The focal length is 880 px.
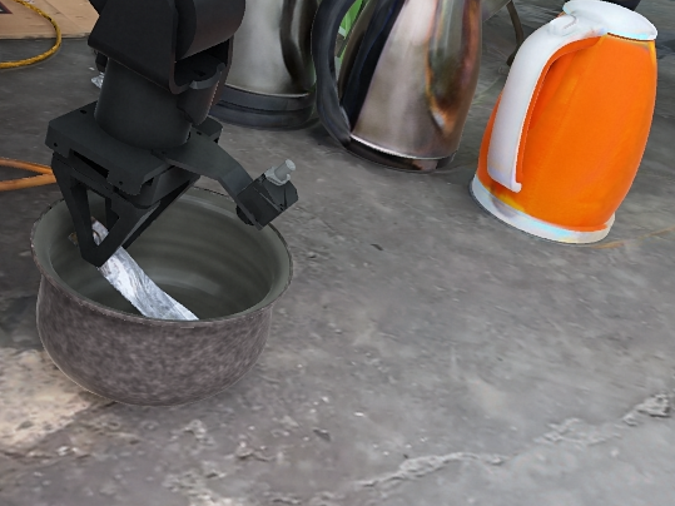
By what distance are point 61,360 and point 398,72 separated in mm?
500

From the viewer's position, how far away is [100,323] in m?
0.515

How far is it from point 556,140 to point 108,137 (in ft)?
1.585

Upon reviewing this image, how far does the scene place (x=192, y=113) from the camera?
0.504m

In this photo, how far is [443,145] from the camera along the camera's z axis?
3.146 feet

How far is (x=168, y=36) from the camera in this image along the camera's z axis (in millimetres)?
460

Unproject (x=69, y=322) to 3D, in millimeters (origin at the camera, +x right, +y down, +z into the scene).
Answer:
(-160, 42, 526)

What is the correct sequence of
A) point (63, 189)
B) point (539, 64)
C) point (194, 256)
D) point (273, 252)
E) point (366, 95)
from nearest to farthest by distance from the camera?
point (63, 189) < point (273, 252) < point (194, 256) < point (539, 64) < point (366, 95)

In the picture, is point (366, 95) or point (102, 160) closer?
point (102, 160)

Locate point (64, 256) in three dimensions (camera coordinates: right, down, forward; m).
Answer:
(-0.188, 0.002, 0.604)

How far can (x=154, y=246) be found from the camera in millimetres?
654

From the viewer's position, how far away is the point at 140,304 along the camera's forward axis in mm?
582

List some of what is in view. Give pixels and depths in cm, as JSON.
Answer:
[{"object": "steel kettle", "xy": [421, 100], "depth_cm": 91.4}, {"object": "orange kettle", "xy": [595, 103], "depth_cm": 82.7}]

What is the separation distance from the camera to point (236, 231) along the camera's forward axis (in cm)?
63.2

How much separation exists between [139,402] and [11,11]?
0.732m

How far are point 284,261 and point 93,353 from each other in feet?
0.455

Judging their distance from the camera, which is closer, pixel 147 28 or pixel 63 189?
pixel 147 28

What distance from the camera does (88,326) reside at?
1.703 ft
